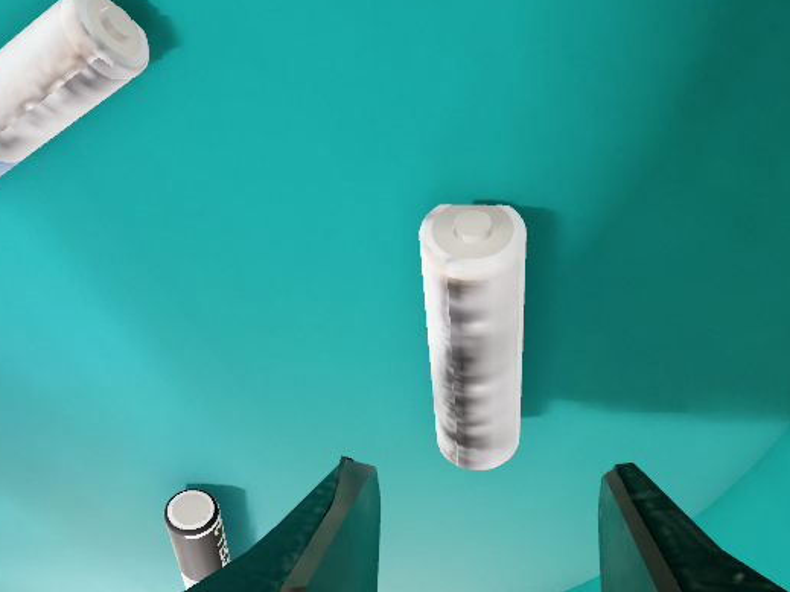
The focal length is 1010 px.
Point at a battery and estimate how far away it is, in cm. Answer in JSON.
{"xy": [468, 309], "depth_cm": 13.6}
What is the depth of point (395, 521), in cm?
21.1
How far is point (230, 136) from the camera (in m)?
0.127
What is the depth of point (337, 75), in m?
0.119
